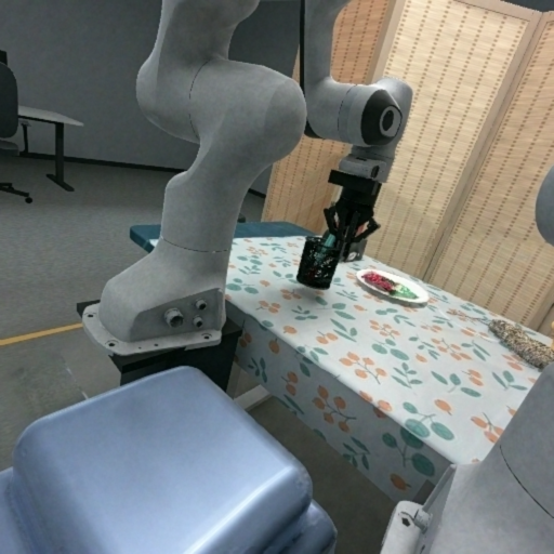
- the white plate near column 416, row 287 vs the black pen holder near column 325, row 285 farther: The white plate
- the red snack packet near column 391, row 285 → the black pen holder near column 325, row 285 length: 28.1 cm
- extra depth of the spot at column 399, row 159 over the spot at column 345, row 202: 67.5 cm
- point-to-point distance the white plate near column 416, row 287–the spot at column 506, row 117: 82.1 cm
